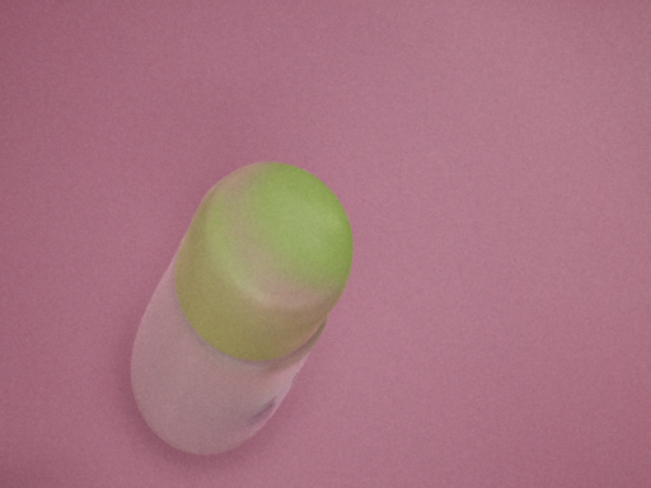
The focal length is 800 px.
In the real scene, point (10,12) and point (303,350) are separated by 7.7 inches, point to point.
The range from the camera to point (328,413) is 10.5 inches.
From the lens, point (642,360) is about 12.4 inches away.
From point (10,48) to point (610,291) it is 10.0 inches.
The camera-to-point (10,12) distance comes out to 12.0 inches.
